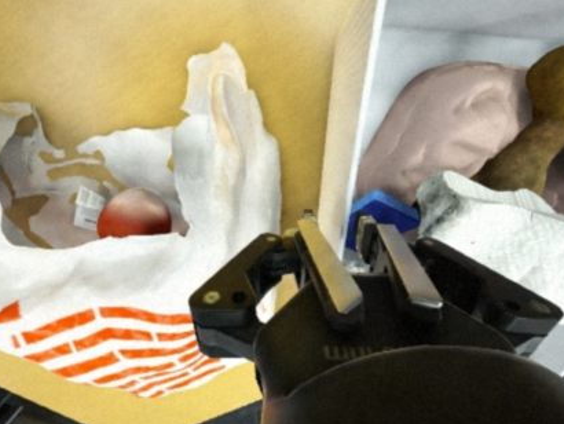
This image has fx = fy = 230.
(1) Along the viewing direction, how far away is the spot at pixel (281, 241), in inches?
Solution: 4.6 inches
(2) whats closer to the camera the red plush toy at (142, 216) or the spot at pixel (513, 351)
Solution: the spot at pixel (513, 351)
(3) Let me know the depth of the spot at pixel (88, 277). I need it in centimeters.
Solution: 23.4 centimeters
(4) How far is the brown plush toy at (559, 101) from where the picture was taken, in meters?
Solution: 0.181 meters
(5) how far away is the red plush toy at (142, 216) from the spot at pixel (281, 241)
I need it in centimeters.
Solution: 19.9 centimeters
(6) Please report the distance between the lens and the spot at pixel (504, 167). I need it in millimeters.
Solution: 207 millimeters
